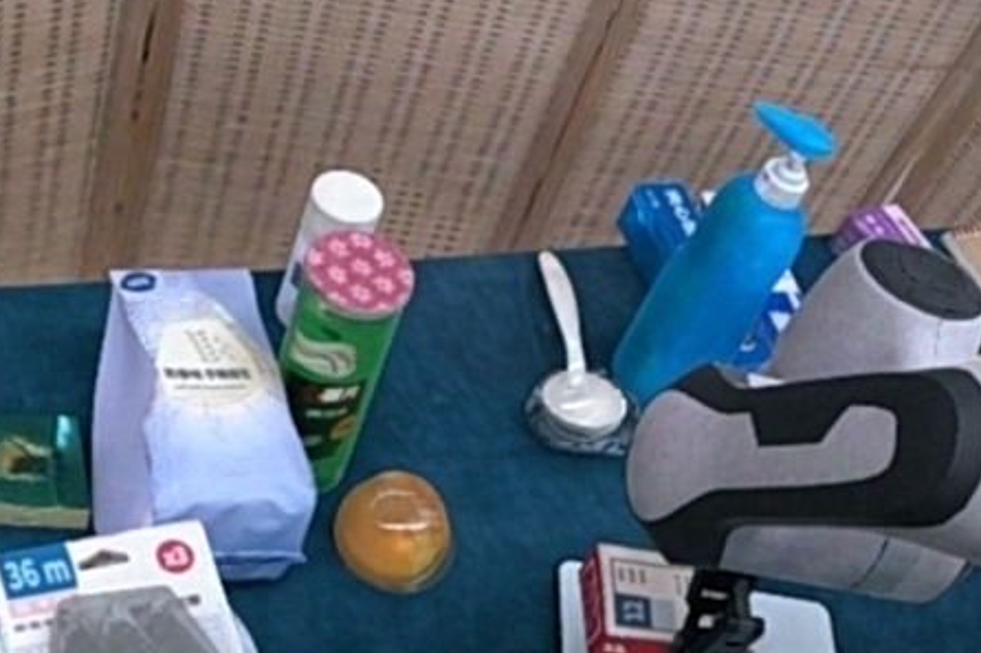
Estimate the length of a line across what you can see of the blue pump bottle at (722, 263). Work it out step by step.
Real size ≈ 8.0 cm
Endpoints: (684, 242), (771, 291)
Apparent size = √((771 - 684)² + (291 - 242)²) = 100 px
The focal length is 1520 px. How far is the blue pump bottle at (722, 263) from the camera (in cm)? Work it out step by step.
Distance = focal length · real size / apparent size = 1520 · 8.0 / 100 = 121.6 cm
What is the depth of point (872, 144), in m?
1.985
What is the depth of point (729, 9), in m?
1.750
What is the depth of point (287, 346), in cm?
101.0
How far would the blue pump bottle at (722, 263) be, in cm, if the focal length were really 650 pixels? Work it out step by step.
Distance = focal length · real size / apparent size = 650 · 8.0 / 100 = 52.0 cm
